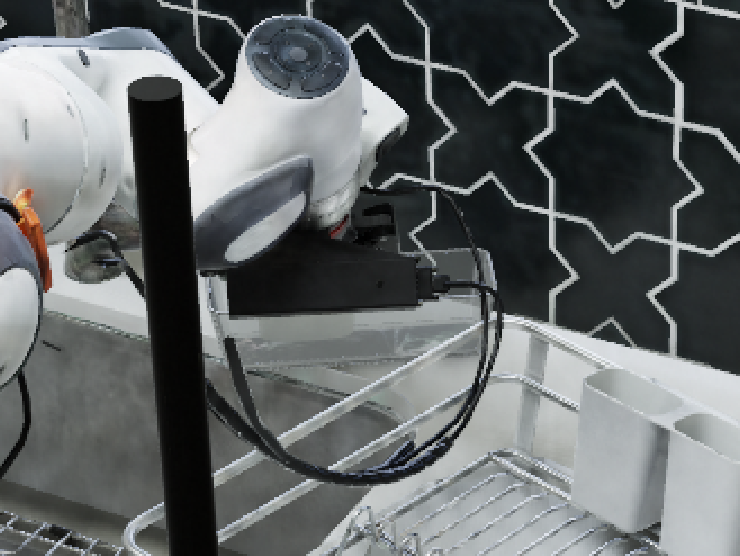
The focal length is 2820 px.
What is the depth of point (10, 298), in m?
1.511
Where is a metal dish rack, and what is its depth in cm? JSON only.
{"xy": [534, 374], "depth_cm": 206.3}
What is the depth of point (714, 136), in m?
2.121
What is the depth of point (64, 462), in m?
2.420
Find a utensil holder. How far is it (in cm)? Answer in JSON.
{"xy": [720, 509], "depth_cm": 191.4}
